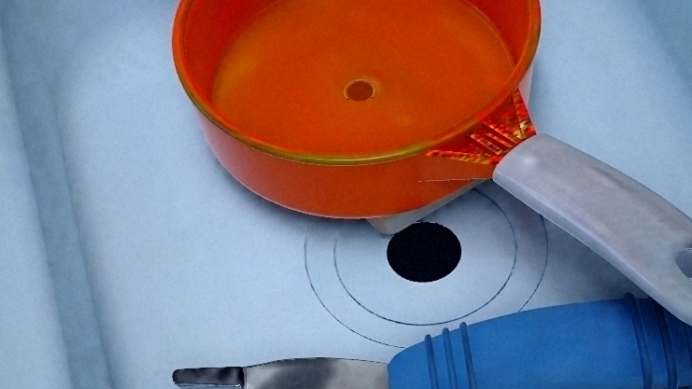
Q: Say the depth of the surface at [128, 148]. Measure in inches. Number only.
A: 16.8
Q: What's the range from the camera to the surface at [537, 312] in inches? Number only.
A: 14.1
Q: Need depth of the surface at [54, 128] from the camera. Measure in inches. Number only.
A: 16.5
